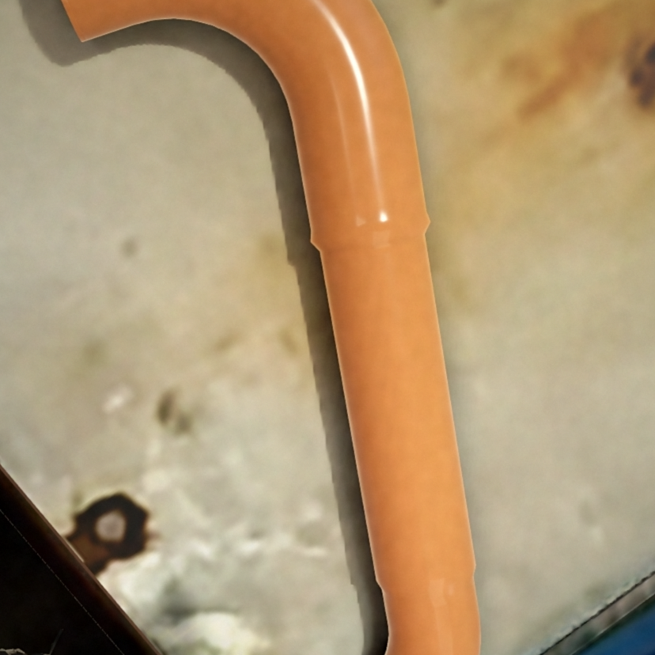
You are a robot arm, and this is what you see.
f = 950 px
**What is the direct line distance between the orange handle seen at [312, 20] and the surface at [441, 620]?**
Somewhere around 5.0 inches.

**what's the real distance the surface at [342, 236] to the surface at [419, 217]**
They're about 0.7 inches apart.

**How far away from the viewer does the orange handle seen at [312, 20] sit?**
7.3 inches.

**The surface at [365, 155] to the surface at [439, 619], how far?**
Estimated: 3.9 inches.

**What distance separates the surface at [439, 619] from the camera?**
Estimated at 8.0 inches.

